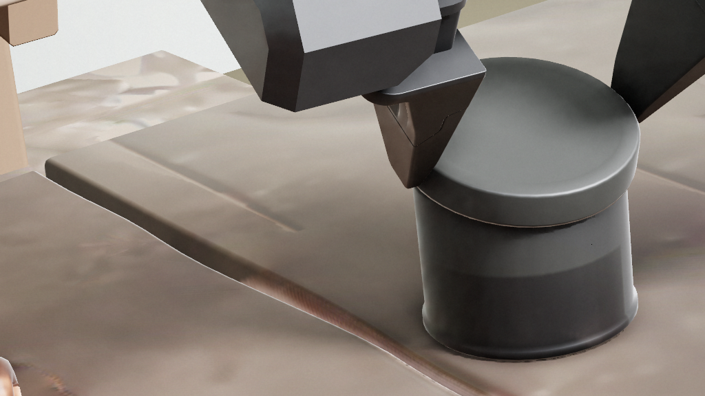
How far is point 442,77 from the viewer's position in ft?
1.540

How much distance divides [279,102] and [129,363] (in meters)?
0.152

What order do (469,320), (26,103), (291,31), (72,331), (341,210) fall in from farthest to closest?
(26,103)
(341,210)
(72,331)
(469,320)
(291,31)

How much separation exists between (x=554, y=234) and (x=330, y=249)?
11.1cm

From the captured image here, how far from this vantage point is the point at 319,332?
58.5 centimetres

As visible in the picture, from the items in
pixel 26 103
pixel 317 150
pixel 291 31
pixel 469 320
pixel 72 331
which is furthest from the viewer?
pixel 26 103

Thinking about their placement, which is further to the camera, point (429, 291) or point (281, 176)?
point (281, 176)

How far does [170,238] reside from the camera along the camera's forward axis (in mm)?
662

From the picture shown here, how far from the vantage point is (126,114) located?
0.854 m

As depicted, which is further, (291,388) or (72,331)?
(72,331)

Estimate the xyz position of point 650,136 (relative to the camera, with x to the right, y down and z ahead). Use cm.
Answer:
(10.0, -2.1, 69.1)

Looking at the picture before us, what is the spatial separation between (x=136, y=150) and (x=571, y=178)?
0.235 m

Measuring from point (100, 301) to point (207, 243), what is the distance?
0.044 m

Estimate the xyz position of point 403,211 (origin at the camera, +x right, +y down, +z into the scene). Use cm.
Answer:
(1.6, 0.4, 65.2)

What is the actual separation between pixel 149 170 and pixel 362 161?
7.3 centimetres

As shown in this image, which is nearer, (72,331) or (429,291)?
(429,291)

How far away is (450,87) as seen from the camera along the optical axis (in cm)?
47.2

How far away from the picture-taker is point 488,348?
551 millimetres

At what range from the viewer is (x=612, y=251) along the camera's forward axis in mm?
549

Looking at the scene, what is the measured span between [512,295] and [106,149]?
230mm

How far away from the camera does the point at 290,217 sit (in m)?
0.656

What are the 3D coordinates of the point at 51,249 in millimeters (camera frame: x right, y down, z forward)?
(-96, 17, 657)

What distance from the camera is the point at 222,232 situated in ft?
2.133
